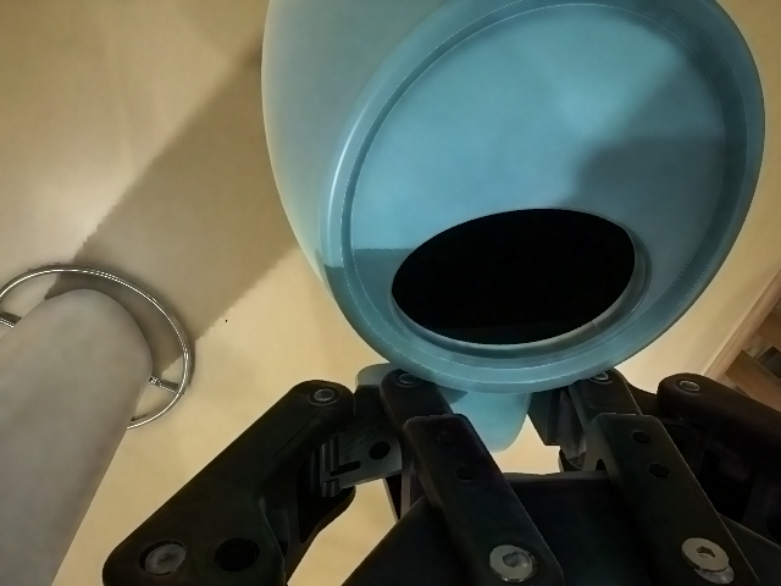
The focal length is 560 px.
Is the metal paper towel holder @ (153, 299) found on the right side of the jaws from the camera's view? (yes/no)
no
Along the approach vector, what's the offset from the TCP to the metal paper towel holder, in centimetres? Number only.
17.8
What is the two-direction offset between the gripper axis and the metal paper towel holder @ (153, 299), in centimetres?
left: 15.9, down: 5.1
